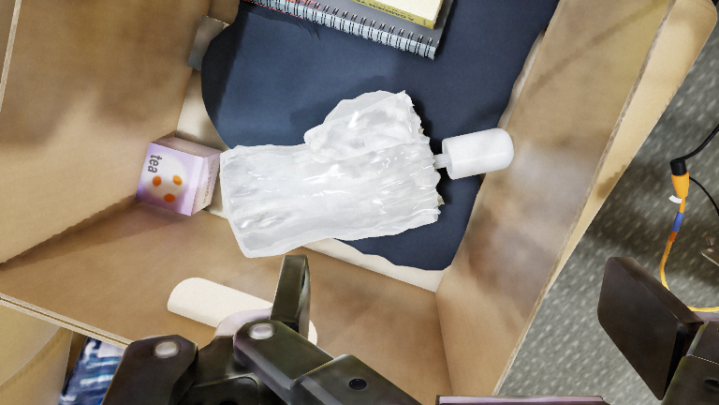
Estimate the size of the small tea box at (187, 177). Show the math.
Physical size ≈ 7.2 cm
Opposite edges: (143, 166), (214, 185)
Size in the image = √((214 - 143)² + (185 - 166)²) = 73 px
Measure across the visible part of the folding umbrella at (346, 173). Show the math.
Physical size ≈ 23.7 cm
Opposite edges: (224, 211), (493, 128)
Size in the image = √((493 - 224)² + (211 - 128)²) = 282 px
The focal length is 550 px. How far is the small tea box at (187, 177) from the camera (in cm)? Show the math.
Distance = focal length × physical size / size in the image = 550 × 7.2 / 73 = 54.2 cm
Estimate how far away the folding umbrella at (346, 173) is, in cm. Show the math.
Distance = focal length × physical size / size in the image = 550 × 23.7 / 282 = 46.2 cm
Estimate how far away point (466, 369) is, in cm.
37.1
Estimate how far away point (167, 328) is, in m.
0.345
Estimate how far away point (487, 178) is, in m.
0.527
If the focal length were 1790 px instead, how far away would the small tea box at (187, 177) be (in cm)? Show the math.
Distance = focal length × physical size / size in the image = 1790 × 7.2 / 73 = 176.5 cm
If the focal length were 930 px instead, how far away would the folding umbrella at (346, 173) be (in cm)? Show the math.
Distance = focal length × physical size / size in the image = 930 × 23.7 / 282 = 78.2 cm
